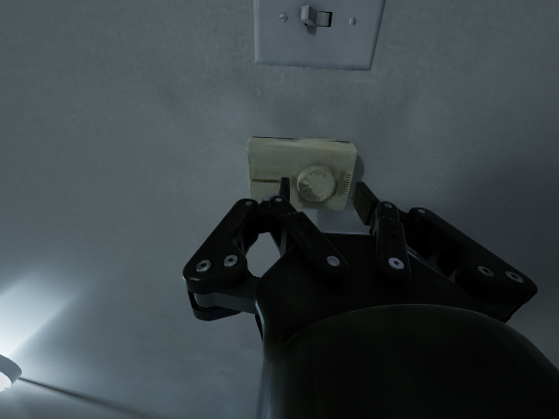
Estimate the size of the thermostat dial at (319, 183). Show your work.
Physical size ≈ 3.9 cm
Endpoints: (296, 183), (335, 183)
Size in the image = 335 − 296 = 39 px
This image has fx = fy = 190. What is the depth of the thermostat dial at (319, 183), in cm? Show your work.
Distance from the camera = focal length × physical size ÷ size in the image = 190 × 3.9 ÷ 39 = 19.0 cm
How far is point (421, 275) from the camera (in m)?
0.077
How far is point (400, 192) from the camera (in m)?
0.248
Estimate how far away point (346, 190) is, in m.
0.198
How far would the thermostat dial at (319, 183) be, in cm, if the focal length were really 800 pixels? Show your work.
Distance from the camera = focal length × physical size ÷ size in the image = 800 × 3.9 ÷ 39 = 80.0 cm
